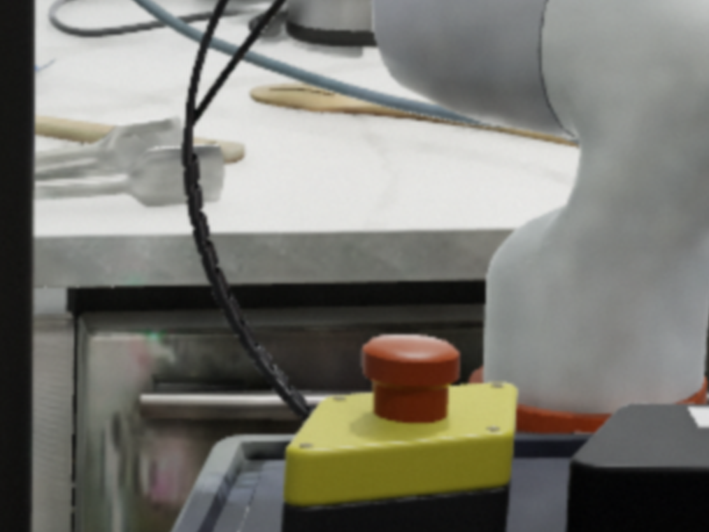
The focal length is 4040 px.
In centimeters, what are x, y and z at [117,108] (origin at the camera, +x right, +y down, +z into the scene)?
(-14.9, -9.9, 254.2)

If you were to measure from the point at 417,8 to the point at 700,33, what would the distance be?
0.540 feet

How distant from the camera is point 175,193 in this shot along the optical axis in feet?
7.579

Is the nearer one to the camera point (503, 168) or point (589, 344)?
point (589, 344)

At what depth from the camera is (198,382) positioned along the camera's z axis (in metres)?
2.285

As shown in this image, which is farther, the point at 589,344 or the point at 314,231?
the point at 314,231

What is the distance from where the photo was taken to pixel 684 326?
1966 millimetres

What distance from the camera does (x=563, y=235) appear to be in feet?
6.370

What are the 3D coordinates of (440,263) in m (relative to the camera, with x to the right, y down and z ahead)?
(0.049, -0.001, 2.295)

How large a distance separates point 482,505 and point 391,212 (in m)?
0.613

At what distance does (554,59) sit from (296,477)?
0.319 meters

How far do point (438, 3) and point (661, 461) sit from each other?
1.150 ft

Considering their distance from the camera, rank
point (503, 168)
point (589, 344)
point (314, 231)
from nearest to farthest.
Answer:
point (589, 344), point (314, 231), point (503, 168)

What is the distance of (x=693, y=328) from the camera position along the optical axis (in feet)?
6.475

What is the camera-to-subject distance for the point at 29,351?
175.7 cm

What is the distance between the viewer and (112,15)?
9.206 ft

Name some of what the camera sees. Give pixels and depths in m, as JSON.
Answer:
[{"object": "cord", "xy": [287, 70], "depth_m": 2.505}]

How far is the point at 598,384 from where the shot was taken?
1.958 meters
